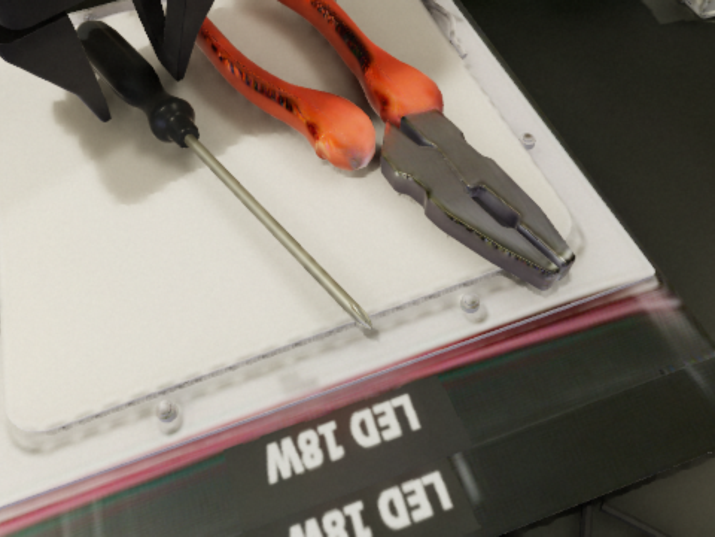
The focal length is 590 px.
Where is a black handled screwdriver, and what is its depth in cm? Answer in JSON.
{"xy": [110, 69], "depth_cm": 22.1}
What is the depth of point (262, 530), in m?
0.155
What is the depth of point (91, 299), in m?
0.188
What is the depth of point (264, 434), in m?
0.168
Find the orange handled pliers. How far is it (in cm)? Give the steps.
Pixel: (483, 211)
Edge pixels: (381, 172), (446, 116)
Apparent size = √((446 − 381)² + (172 − 116)²) = 86 px
True size ≈ 2.9 cm
Depth = focal length × true size / apparent size = 590 × 2.9 / 86 = 19.9 cm
